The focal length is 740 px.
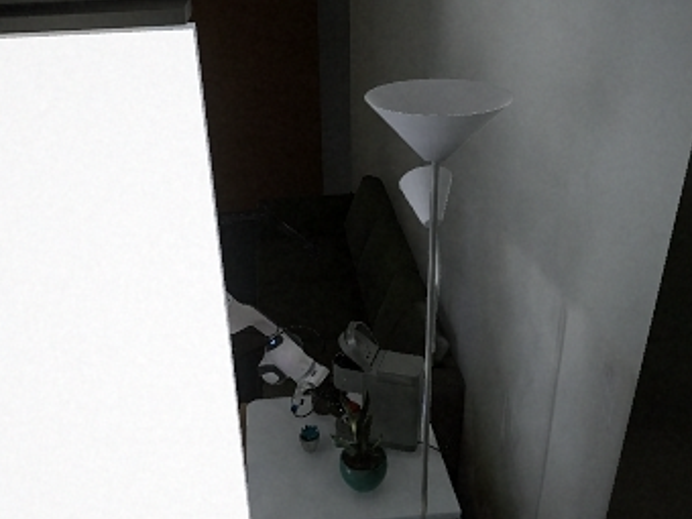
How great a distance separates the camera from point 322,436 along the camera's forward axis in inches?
91.70

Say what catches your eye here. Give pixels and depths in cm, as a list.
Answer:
- snake plant (369, 475): 203.2 cm

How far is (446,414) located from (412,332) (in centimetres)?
33.0

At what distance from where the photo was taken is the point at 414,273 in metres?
3.179

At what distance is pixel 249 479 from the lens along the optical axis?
84.74 inches

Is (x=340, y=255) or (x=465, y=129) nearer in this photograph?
(x=465, y=129)

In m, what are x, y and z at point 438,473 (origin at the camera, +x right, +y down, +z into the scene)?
(0.278, 0.638, 2.170)

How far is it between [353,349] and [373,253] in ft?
4.592

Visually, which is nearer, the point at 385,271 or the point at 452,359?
the point at 452,359

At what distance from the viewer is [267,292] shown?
3.726m

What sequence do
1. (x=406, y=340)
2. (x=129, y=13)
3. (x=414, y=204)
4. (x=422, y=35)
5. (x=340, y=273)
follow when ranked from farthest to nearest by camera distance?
1. (x=340, y=273)
2. (x=422, y=35)
3. (x=406, y=340)
4. (x=414, y=204)
5. (x=129, y=13)

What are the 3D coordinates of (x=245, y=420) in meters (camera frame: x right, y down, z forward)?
(-0.343, 0.547, 2.470)

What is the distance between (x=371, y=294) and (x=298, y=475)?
1339 mm

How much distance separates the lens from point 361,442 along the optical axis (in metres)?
2.093

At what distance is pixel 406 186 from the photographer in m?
1.668

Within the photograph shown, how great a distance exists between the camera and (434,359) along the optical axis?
274.3 cm

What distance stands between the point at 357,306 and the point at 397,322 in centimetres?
66.1

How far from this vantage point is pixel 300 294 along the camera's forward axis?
3683 millimetres
